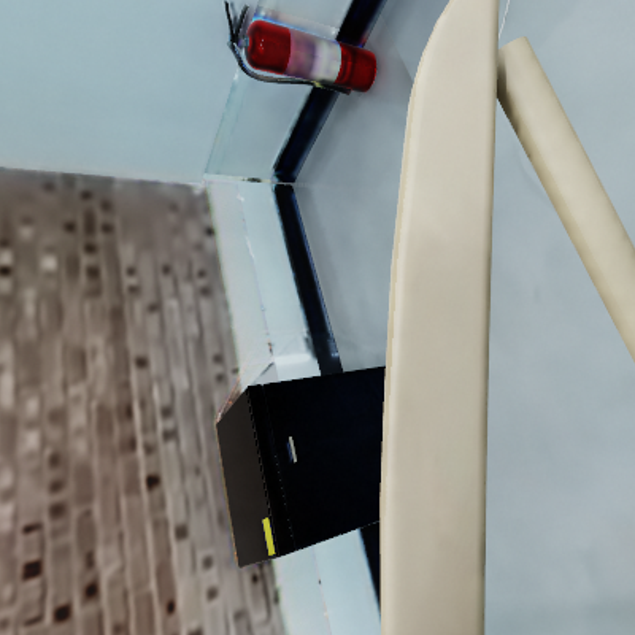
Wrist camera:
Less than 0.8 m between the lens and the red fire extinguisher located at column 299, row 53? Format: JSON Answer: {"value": false}
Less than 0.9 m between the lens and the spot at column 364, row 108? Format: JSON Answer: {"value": false}
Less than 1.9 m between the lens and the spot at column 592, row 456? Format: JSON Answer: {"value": true}
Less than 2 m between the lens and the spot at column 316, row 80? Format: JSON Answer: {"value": true}
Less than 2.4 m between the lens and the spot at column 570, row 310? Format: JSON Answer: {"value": true}
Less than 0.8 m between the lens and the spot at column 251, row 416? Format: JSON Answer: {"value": false}
